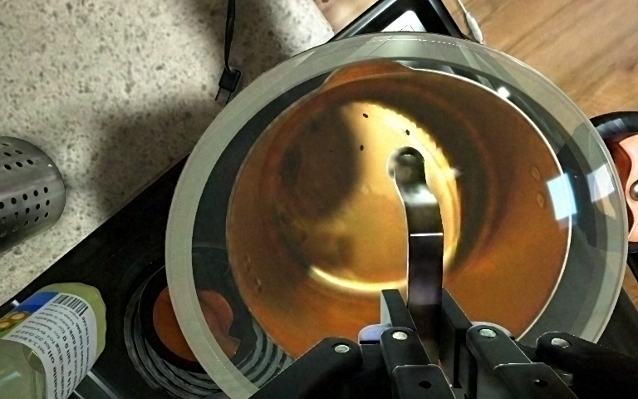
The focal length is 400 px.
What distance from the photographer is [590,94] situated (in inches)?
46.68

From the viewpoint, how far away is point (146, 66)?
0.421 meters

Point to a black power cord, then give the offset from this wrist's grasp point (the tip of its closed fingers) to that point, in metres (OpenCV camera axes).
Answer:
(233, 79), offset (-0.127, -0.170, 0.243)

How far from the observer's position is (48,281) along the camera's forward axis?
1.413 feet

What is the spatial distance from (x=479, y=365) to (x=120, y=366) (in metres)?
0.472

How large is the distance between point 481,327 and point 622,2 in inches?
55.52

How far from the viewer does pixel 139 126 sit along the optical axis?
1.437ft

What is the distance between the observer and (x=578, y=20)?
1.134 m

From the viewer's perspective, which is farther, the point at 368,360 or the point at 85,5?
the point at 85,5

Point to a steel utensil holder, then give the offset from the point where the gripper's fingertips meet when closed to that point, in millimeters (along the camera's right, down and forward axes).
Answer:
[25,179], offset (-336, -66, 236)

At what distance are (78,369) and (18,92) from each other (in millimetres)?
299

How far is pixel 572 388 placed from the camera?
4.44 inches

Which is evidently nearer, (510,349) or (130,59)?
(510,349)

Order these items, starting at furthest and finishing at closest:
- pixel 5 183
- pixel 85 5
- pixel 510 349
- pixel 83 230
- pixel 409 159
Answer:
pixel 83 230
pixel 85 5
pixel 5 183
pixel 409 159
pixel 510 349

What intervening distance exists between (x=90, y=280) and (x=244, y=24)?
321 mm

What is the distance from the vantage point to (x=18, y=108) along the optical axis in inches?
17.20

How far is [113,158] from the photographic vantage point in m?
0.448

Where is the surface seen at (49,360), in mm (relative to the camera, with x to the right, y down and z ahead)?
(-227, 135, 335)

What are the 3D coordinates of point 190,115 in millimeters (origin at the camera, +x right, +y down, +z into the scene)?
(-140, -91, 433)
